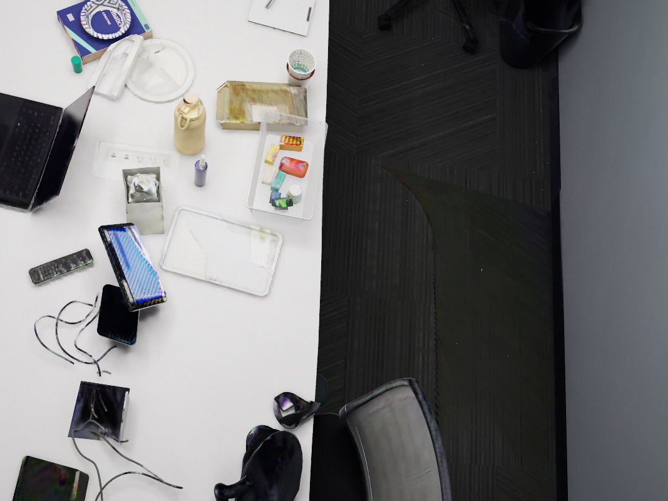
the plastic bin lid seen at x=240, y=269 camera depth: 2.55 m.
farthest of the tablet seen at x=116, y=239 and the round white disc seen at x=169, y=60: The round white disc.
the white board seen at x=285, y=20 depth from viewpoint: 2.85 m.
